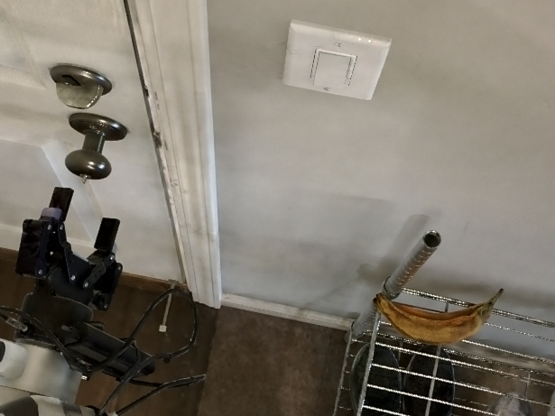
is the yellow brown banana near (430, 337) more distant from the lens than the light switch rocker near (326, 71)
Yes

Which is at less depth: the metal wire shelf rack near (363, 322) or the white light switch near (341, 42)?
The white light switch

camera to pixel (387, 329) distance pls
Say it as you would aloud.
Two hundred two centimetres

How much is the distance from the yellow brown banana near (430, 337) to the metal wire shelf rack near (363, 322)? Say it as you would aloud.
Thirty-seven centimetres

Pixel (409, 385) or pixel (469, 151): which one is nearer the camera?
Pixel (469, 151)

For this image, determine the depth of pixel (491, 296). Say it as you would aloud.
One hundred sixty-one centimetres

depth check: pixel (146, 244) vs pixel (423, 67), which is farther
Pixel (146, 244)

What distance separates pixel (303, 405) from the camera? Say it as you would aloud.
Two hundred four centimetres

